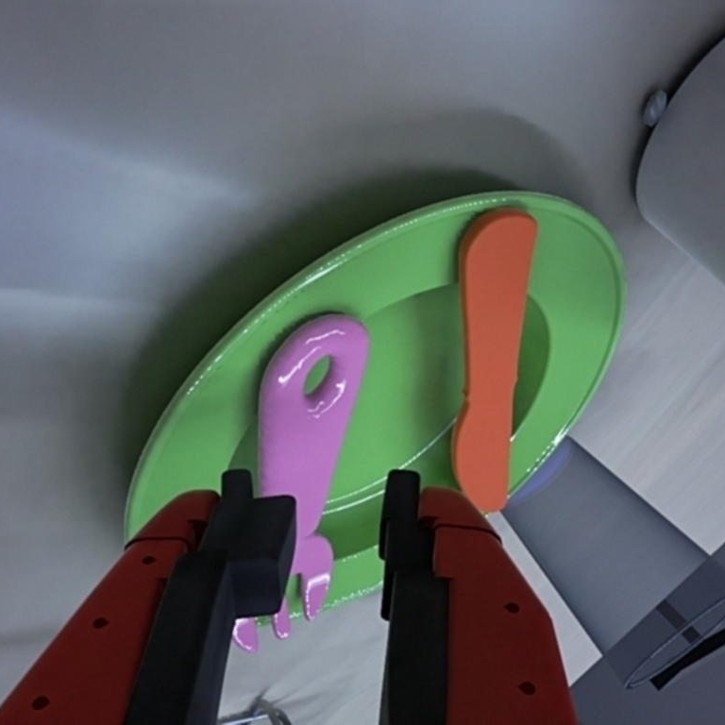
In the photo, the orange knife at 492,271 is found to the right of the gripper.
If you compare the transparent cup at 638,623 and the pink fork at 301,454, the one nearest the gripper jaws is the pink fork.
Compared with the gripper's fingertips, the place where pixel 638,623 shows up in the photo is lower.
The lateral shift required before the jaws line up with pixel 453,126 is 2 cm right.
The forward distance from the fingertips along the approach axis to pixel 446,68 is 5 cm.
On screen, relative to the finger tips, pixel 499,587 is lower.
